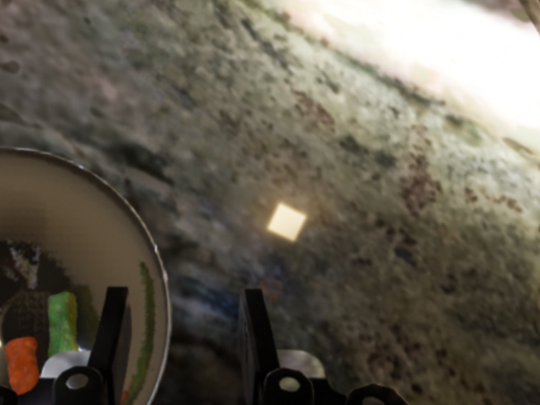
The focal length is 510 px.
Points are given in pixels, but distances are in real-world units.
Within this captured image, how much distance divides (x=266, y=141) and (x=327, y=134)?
0.102ft

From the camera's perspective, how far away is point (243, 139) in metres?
0.257

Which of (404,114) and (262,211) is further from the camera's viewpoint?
(404,114)

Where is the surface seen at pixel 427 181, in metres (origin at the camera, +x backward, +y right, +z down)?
(-0.268, 0.076, -0.010)

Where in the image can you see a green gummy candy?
[64, 308]

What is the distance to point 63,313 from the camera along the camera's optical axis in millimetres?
209

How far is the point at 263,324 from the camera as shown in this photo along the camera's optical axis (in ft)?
0.489

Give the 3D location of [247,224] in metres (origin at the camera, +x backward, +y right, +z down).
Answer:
(-0.246, -0.011, 0.010)

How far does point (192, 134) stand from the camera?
9.98 inches

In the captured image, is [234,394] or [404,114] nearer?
[234,394]

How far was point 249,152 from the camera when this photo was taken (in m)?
0.256

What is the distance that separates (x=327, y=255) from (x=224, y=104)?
0.091m

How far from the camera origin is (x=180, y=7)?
0.272m

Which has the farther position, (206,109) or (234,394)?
(206,109)

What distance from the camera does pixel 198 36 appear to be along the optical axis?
26.9 cm

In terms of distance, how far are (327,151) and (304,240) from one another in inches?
1.86

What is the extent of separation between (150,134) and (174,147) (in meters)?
0.014

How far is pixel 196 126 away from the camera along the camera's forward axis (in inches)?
10.04
